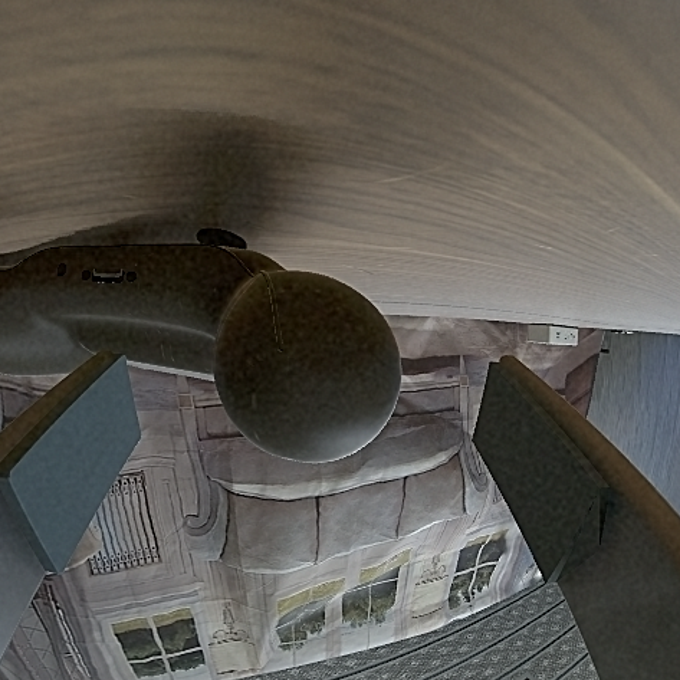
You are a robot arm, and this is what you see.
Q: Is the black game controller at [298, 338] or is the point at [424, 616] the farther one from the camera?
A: The point at [424, 616].
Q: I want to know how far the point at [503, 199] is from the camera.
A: Roughly 9.2 cm.
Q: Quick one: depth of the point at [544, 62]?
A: Roughly 3.8 cm.
